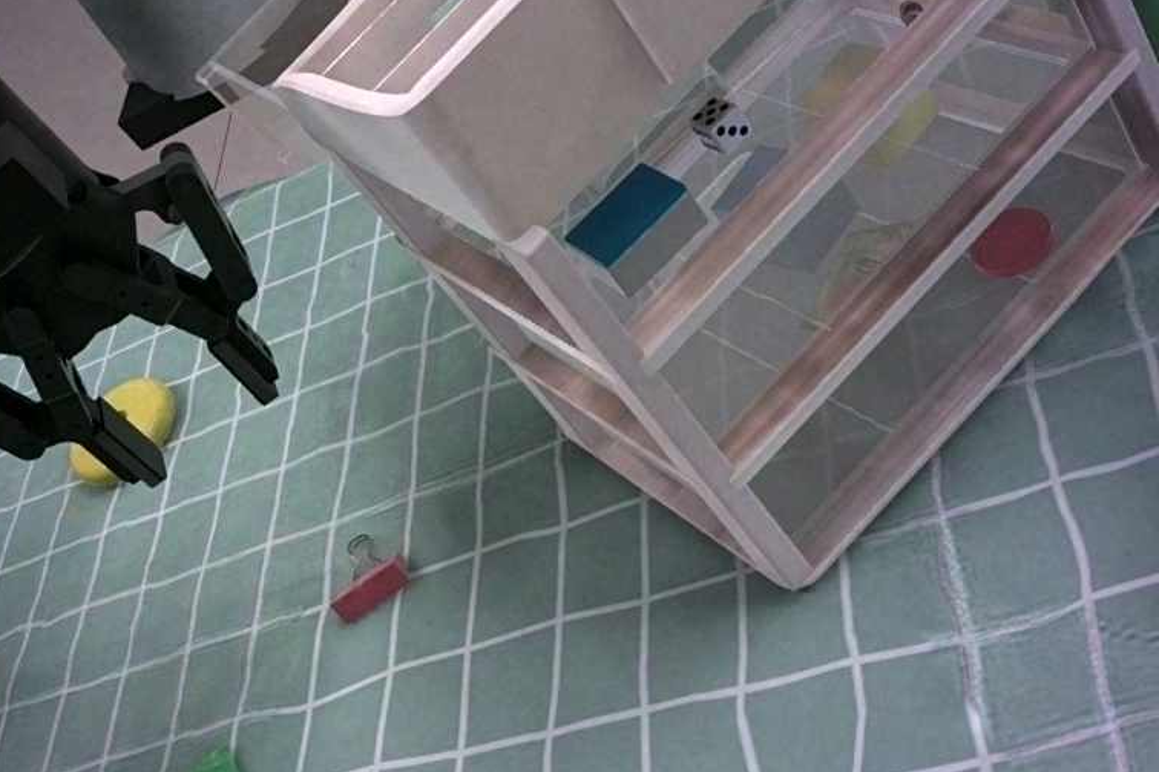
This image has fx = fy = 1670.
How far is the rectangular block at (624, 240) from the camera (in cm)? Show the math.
Actual size ≈ 5.1 cm
Edges: (591, 274), (682, 184)
Size in the image = sqrt((682 - 591)^2 + (274 - 184)^2) = 128 px
Distance = focal length * actual size / size in the image = 1670 * 5.1 / 128 = 66.5 cm
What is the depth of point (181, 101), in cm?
111.2
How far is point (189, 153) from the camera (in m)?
0.595
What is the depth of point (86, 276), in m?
0.584
